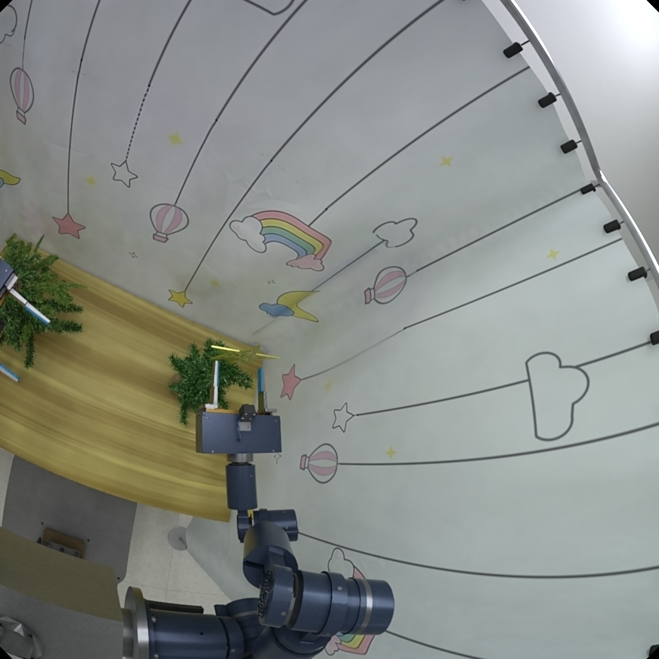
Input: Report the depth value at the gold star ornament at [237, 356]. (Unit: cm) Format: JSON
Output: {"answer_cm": 59.7}
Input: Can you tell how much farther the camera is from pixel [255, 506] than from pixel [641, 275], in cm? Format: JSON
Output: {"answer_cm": 23.7}
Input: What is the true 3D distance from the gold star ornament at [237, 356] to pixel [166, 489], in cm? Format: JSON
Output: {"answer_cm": 55.7}
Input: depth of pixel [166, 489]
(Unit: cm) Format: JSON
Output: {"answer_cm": 77.4}
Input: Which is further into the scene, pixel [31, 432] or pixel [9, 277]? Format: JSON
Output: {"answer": "pixel [31, 432]"}
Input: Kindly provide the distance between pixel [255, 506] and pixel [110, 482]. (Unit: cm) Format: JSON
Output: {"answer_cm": 53.4}
